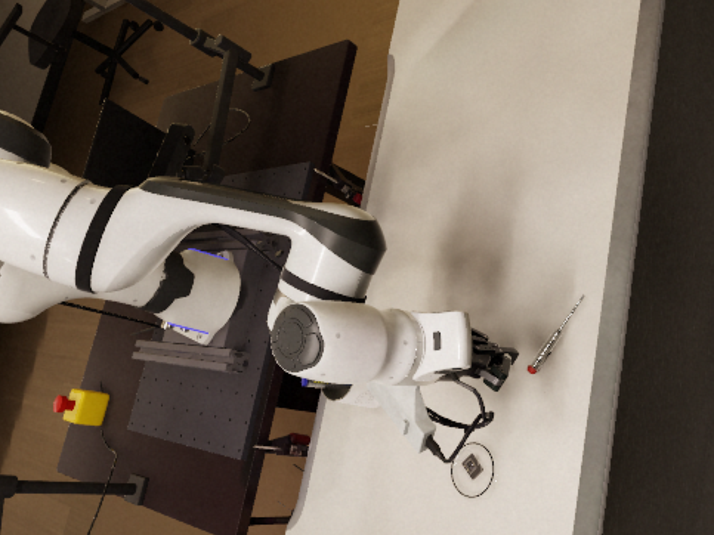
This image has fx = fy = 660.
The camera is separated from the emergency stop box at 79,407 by 64.6 inches.
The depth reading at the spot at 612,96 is 38.4 inches.
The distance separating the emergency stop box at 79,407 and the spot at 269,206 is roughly 43.6 inches.
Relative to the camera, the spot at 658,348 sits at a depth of 19.0 inches.
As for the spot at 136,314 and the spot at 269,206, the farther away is the spot at 136,314.
